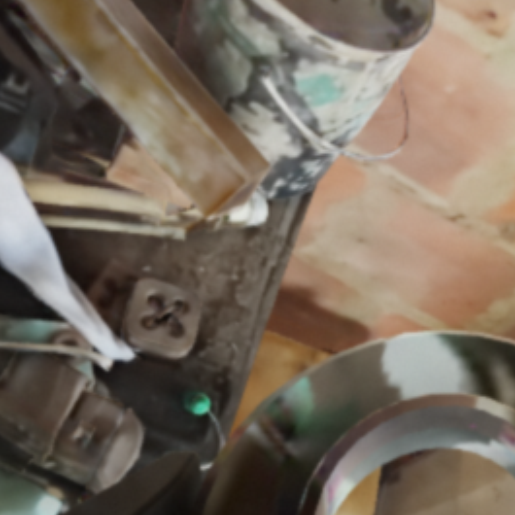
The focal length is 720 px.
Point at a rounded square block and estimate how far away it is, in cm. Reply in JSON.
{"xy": [162, 300], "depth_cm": 48.2}
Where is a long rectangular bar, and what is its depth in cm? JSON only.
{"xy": [173, 102], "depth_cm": 41.3}
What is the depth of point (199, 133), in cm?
41.6
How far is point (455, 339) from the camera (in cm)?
11.6
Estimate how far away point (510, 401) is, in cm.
11.1
